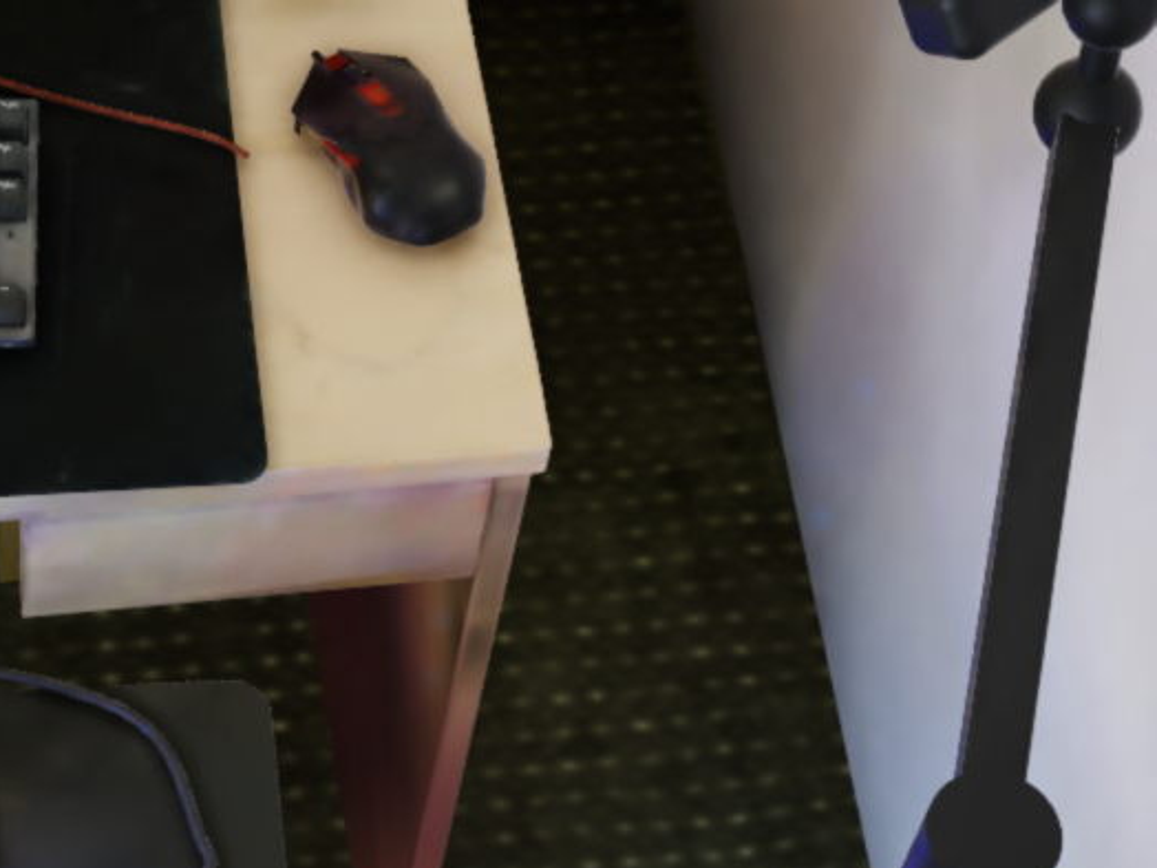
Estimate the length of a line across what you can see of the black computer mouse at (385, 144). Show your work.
True size ≈ 6.1 cm
Endpoints: (342, 177), (441, 103)
Size in the image = √((441 − 342)² + (177 − 103)²) = 124 px
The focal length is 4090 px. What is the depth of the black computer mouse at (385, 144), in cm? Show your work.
Depth = focal length × true size ÷ size in the image = 4090 × 6.1 ÷ 124 = 201.2 cm
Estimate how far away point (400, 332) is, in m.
1.990
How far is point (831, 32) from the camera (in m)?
2.620
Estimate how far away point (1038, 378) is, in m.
1.332
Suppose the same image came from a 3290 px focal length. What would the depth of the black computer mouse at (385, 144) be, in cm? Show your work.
Depth = focal length × true size ÷ size in the image = 3290 × 6.1 ÷ 124 = 161.8 cm
